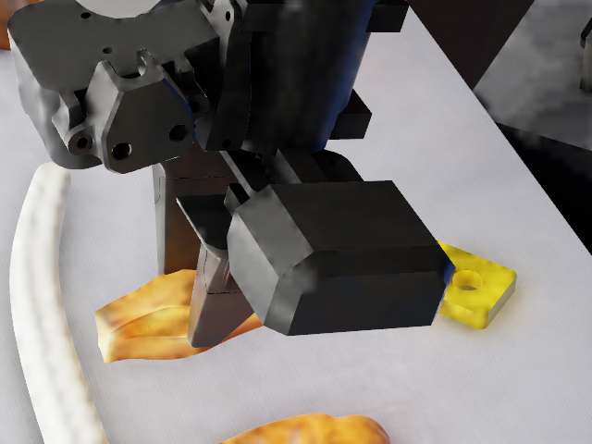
* **point (506,226) range from camera:** 83.5 centimeters.
* **the green onion at (59,414) distance to camera:** 72.5 centimeters.
* **d(the green onion at (59,414), point (42,375)):** 2.2 centimeters.
* **front-most of point (580,275), point (204,142):** Point (204,142).
